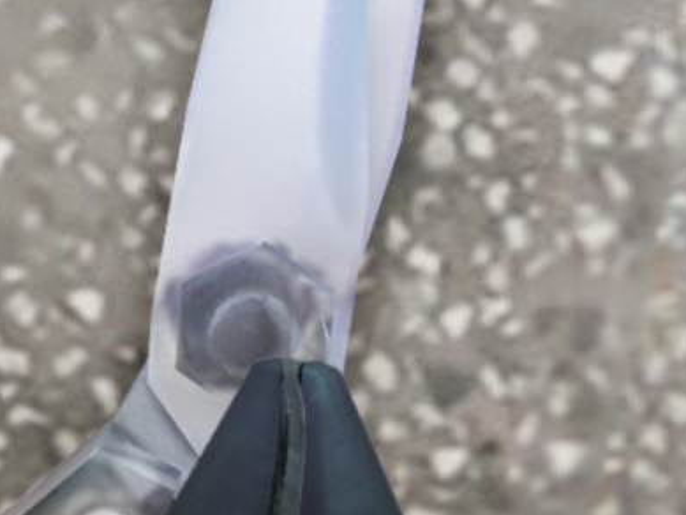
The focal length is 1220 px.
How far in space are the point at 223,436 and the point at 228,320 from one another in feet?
0.080

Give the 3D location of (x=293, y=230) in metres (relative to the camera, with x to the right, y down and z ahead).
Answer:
(-0.005, -0.003, 0.113)

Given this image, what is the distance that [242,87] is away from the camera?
0.110 metres

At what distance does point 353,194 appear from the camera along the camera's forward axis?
0.368 feet

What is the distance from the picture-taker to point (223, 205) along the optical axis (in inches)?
4.43

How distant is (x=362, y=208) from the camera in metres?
0.112

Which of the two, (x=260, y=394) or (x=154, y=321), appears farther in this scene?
(x=154, y=321)

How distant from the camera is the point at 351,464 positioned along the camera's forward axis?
0.082 m

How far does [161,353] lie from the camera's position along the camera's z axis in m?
0.115

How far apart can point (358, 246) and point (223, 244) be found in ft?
0.041

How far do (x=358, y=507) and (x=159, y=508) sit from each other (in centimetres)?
4.4

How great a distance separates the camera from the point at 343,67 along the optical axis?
0.110 m

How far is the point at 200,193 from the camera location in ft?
0.369

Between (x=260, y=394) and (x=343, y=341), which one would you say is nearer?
(x=260, y=394)

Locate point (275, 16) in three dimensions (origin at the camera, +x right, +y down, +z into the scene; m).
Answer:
(-0.006, -0.022, 0.109)

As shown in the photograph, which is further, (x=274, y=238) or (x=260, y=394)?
(x=274, y=238)

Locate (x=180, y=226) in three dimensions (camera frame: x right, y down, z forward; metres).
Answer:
(-0.015, -0.003, 0.113)

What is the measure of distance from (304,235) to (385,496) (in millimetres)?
39

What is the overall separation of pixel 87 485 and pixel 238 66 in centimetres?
4.2

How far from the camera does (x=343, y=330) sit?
4.52 inches
